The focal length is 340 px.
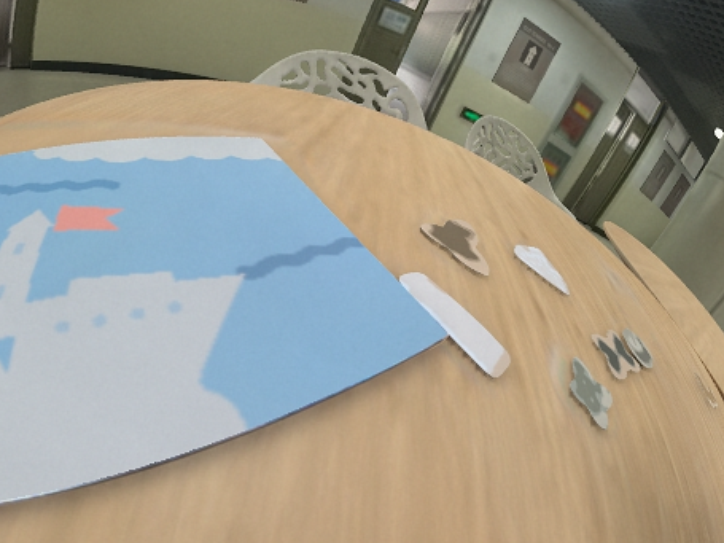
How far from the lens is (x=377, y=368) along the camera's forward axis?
12.7 cm

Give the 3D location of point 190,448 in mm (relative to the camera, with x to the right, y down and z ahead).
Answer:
(-48, 50, 79)

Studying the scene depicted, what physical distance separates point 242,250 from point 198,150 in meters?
0.10

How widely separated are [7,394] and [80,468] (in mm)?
36

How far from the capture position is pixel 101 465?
6.2cm

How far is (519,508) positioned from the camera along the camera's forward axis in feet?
0.33

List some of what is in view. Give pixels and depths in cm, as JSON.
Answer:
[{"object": "light blue rectangular slab", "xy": [48, 368], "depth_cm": 7.2}, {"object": "grey sticker", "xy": [597, 410], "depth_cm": 16.0}, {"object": "chair", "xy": [544, 190], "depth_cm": 143.4}, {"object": "brown sticker", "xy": [462, 242], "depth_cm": 24.9}]

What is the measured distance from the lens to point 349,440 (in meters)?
0.10

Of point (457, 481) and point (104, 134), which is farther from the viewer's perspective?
point (104, 134)

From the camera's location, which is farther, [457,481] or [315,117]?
[315,117]

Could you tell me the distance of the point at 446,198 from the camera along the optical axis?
1.052 feet

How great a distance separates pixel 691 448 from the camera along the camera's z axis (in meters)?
0.17

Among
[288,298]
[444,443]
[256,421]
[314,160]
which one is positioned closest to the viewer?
[256,421]

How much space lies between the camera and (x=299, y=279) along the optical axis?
14.9 cm

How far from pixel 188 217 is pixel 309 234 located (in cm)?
6.3

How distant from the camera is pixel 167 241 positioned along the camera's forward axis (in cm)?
13.4

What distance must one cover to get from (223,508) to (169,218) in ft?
0.42

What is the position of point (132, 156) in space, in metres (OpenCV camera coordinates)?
(-0.139, -0.070, 0.167)
